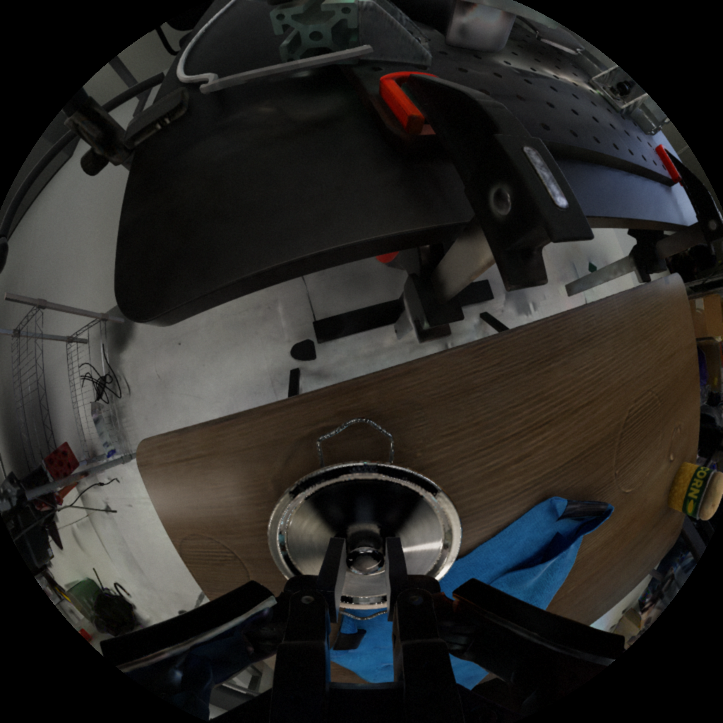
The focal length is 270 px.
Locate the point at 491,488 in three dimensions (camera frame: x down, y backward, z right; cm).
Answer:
(8.3, -15.0, 8.5)

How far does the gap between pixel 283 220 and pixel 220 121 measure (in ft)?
0.300

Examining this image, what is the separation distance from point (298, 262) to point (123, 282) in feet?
0.296

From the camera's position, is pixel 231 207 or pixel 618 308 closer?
pixel 231 207

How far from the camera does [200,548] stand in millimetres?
147

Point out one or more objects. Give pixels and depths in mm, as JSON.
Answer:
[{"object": "silver pot", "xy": [372, 424], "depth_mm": 126}]

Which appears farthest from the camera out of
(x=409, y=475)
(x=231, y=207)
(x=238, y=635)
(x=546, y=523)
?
(x=546, y=523)

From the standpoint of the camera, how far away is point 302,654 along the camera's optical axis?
35mm

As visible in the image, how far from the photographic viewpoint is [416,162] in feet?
0.292

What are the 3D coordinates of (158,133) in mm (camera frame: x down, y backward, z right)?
(-145, -92, -129)

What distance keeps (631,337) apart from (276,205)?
0.924 feet

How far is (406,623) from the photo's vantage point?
0.050 metres

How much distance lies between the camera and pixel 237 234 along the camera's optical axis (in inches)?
3.50

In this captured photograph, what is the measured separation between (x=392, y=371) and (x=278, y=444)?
80 mm

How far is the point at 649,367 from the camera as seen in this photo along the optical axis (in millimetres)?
152

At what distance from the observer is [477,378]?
0.151m

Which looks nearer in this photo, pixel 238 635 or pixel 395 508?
pixel 238 635

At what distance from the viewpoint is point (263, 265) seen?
3.48 inches
